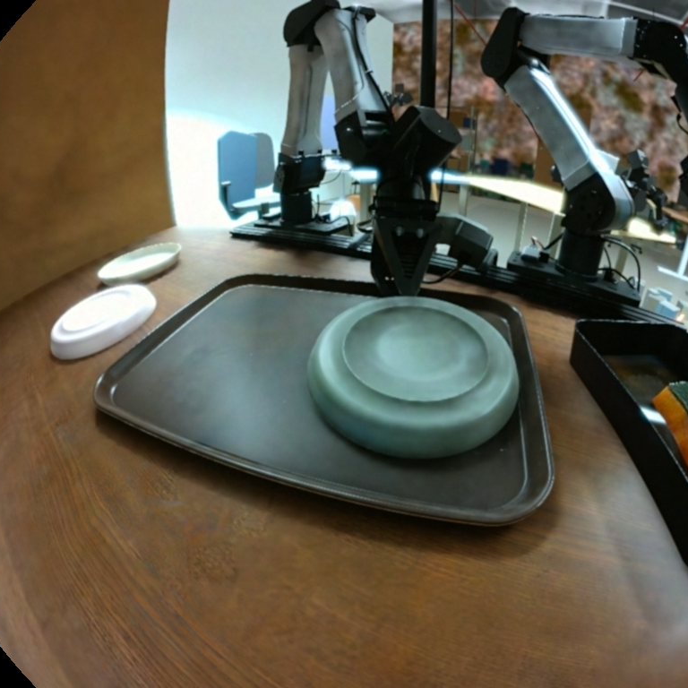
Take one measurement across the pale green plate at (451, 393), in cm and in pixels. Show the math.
Real span ≈ 16.7 cm
Edges: (306, 377), (517, 377)
Span in the image = 517 - 306 = 211 px
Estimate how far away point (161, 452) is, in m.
0.210
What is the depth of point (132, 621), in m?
0.104
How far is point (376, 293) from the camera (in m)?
0.427
